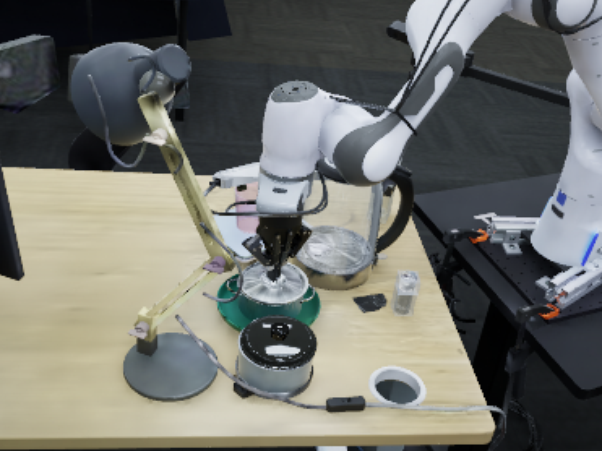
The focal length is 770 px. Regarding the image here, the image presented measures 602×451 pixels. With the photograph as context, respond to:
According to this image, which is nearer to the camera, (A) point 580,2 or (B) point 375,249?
(A) point 580,2

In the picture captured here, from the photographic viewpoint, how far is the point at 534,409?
234.8 cm

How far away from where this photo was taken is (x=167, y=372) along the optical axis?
47.83 inches

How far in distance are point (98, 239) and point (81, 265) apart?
87mm

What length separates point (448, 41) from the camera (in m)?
1.140

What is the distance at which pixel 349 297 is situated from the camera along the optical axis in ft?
4.707

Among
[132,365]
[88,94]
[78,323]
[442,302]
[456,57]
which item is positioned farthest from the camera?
[442,302]

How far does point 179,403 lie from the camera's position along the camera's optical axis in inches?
46.32

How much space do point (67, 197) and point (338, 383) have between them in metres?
0.733

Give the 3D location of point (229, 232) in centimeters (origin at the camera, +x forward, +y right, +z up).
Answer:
(152.4, -14.1, -1.4)

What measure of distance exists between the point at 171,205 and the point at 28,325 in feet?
1.454

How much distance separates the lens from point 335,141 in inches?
45.43

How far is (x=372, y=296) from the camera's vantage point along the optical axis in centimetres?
144.5

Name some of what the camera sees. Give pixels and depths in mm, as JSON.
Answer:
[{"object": "clear container", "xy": [409, 296], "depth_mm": 1378}, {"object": "desk lamp", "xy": [124, 109], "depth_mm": 1065}]

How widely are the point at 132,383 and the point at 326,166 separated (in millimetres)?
491

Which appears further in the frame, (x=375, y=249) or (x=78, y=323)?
(x=375, y=249)

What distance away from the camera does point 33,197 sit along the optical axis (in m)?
1.604

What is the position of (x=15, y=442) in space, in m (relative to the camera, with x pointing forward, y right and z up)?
(1.096, -0.401, -0.304)
